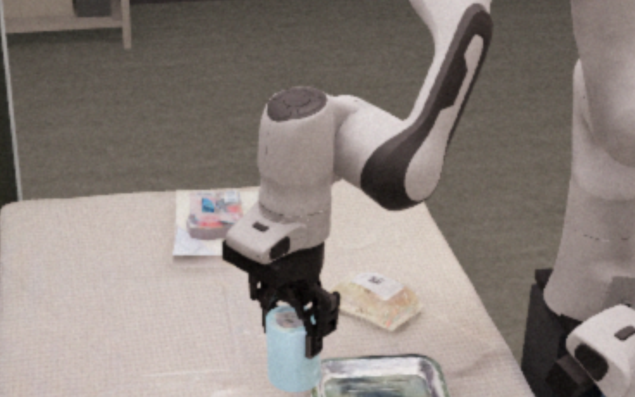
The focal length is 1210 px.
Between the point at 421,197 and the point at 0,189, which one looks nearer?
the point at 421,197

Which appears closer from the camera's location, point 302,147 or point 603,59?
point 302,147

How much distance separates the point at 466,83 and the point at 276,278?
1.036 feet

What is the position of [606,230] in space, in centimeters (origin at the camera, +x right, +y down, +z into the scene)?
(41.5, 4.6, 172.7)

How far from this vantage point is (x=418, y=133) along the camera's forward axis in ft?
4.501

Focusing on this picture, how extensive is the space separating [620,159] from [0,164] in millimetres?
1570

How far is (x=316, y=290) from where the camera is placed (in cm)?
147.4

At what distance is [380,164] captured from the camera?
4.487 feet

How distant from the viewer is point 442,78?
4.524 feet

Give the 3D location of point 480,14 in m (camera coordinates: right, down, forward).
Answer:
(0.189, -0.213, 1.397)

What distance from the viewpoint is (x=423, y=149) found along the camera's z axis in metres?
1.374

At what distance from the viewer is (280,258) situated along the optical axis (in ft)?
4.650

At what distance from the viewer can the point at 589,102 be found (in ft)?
5.343

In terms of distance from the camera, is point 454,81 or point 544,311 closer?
point 454,81

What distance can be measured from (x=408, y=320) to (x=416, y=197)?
1.461 feet

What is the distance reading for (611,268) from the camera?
1.752m

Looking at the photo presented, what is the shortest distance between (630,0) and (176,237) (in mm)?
811
